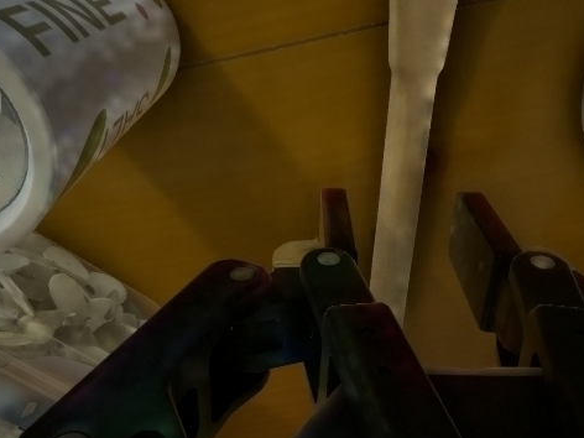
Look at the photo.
Question: From the camera's point of view, is the wooden spoon at pixel (412, 53) more than 3 inches away?
1: Yes
2: No
Answer: 1

Question: From the camera's point of view, is point (559, 78) more than 9.4 inches away?
1: No
2: Yes
Answer: 1

Question: From the camera's point of view, is point (26, 125) more than 2 inches away?
1: Yes
2: No
Answer: 1

Question: From the camera's point of view, is point (110, 175) more than 20 inches away?
1: No
2: Yes
Answer: 1

Question: From the camera's point of view, is point (499, 130) more than 13 inches away?
1: Yes
2: No
Answer: 2

Question: From the camera's point of view, is point (150, 249) more than 20 inches away?
1: No
2: Yes
Answer: 1

Question: Which object lies further away from the lens, point (93, 32) or point (309, 129)?
1: point (93, 32)
2: point (309, 129)
Answer: 2

Question: how far point (110, 175) from the wooden spoon at pixel (412, 53)
1: 1.9 inches
2: 3.9 inches
Answer: 2

